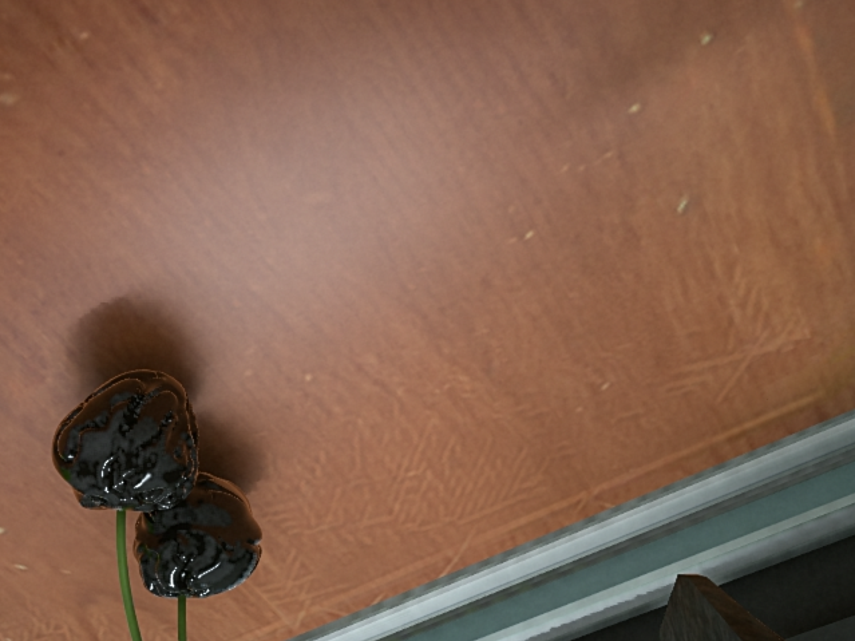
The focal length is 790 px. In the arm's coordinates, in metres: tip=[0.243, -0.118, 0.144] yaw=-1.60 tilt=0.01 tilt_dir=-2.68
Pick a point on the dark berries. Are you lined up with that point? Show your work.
Dark berries: pixel (155, 446)
Going straight down, the gripper lands at: (304, 274)
Offset right in the image ~ -0.028 m
Offset up in the image ~ -0.022 m
Image right, in the arm's axes = (cos(yaw), sin(yaw)) = (cos(-1.60), sin(-1.60)) = (-0.029, -1.000)
Image up, in the arm's axes = (-sin(yaw), cos(yaw)) = (1.000, -0.029)
Move = offset right * image right + offset up * image up = -0.028 * (-0.029, -1.000) + (-0.022) * (1.000, -0.029) = (-0.021, 0.029) m
Goal = tip + move = (0.243, -0.118) + (-0.021, 0.029) = (0.222, -0.089) m
Distance to move = sqrt((-0.021)**2 + 0.029**2) = 0.036 m
Lined up (within 0.02 m)? 0.036 >= 0.02, so no
